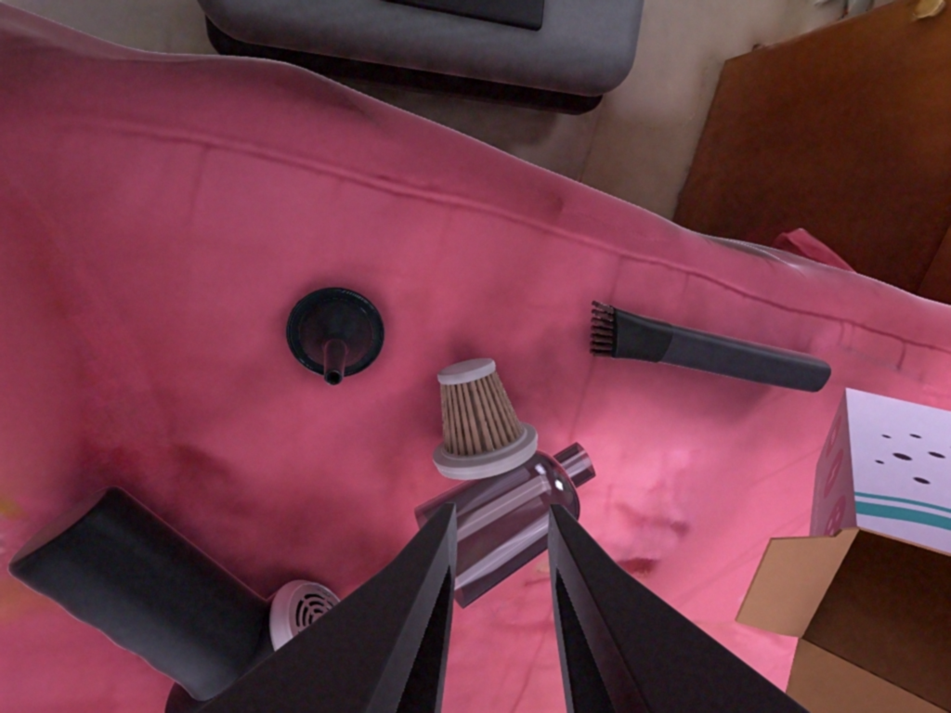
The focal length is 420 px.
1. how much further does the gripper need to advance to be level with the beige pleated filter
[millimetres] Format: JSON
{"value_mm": 77}
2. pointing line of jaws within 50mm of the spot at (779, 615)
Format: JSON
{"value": false}
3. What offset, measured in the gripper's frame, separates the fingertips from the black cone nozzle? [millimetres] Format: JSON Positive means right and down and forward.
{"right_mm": -73, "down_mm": -32, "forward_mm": 76}
